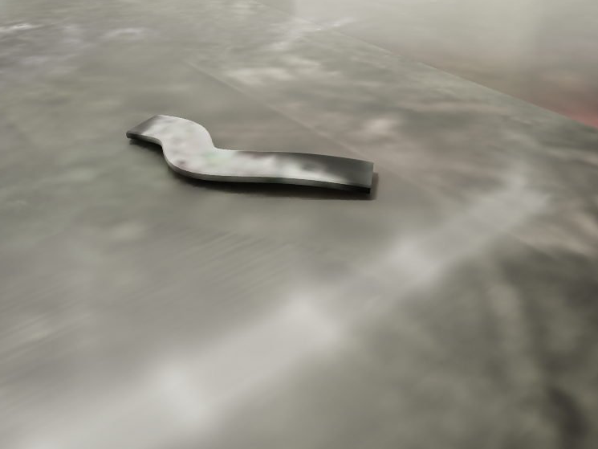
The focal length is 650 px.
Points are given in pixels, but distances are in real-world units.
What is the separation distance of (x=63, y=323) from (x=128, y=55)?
162 mm

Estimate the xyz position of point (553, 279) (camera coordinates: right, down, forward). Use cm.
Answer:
(5.9, 1.3, 15.0)

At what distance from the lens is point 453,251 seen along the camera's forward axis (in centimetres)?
15.9

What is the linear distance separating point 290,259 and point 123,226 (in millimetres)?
46

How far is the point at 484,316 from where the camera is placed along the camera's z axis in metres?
0.14

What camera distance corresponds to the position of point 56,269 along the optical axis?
15.3 cm

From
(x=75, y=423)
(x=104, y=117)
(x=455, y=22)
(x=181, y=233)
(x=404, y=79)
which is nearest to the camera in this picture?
(x=75, y=423)

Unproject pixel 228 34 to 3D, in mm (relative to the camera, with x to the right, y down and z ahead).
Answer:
(-32, -85, 292)

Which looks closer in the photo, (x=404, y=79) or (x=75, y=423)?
(x=75, y=423)

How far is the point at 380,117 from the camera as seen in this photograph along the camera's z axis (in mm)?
221

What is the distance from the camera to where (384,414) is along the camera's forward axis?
11.9cm

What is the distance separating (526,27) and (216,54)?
5.66 inches

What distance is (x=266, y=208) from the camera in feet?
0.57

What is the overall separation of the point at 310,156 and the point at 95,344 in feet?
0.27

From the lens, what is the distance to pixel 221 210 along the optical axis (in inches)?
6.86

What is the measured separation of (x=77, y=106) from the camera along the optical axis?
0.751ft

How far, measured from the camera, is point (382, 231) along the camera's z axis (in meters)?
0.17

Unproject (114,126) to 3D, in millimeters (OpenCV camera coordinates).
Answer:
(-61, -33, 216)

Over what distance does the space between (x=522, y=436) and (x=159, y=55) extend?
0.701ft

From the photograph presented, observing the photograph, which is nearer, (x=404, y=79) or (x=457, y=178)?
(x=457, y=178)

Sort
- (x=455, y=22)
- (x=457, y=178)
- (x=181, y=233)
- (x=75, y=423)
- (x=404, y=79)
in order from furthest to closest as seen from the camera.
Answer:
(x=455, y=22)
(x=404, y=79)
(x=457, y=178)
(x=181, y=233)
(x=75, y=423)

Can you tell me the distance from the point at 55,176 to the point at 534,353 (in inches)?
5.42
